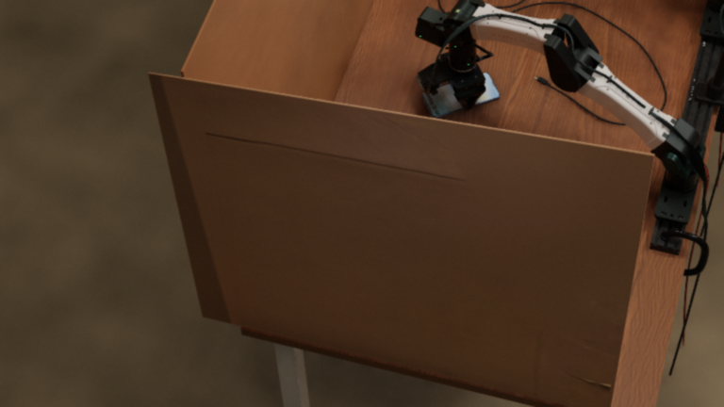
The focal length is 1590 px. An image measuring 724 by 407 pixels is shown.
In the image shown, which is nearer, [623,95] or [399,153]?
[399,153]

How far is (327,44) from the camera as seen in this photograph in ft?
11.023

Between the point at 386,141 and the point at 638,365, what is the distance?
865mm

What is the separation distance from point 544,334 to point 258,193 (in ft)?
1.874

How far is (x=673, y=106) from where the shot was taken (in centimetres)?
341.3

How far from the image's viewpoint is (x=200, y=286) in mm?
3053

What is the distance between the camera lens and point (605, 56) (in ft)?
11.469

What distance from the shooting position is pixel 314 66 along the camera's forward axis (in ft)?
10.823

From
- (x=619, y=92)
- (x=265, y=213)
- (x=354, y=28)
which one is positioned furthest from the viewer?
(x=354, y=28)

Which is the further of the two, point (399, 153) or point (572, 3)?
point (572, 3)

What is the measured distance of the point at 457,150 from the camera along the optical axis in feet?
8.033

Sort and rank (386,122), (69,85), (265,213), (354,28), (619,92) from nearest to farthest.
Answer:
(386,122), (265,213), (619,92), (354,28), (69,85)

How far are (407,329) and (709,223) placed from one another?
143.7 centimetres

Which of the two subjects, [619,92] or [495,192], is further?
[619,92]

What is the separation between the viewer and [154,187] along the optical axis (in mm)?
4239

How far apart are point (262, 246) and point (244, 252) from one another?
51 millimetres

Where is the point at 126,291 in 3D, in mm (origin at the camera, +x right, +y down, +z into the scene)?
(-601, 225, 4059)

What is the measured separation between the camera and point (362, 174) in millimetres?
2579

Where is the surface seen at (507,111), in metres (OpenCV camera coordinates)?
(0.313, -0.198, 3.419)

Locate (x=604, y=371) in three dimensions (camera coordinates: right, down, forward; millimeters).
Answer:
(439, 304, 2873)

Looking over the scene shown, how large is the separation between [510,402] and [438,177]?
1.446 metres

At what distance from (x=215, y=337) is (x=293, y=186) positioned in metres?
1.383

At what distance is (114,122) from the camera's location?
436.8 centimetres
